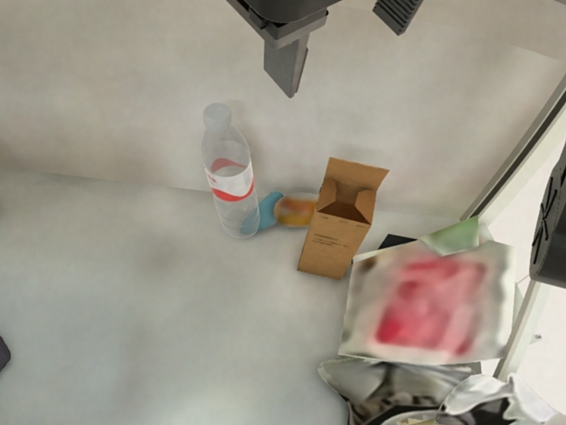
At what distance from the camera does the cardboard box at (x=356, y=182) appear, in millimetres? 457 mm.
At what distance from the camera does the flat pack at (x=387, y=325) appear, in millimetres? 479 mm.
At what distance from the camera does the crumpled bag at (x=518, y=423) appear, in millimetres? 403 mm.
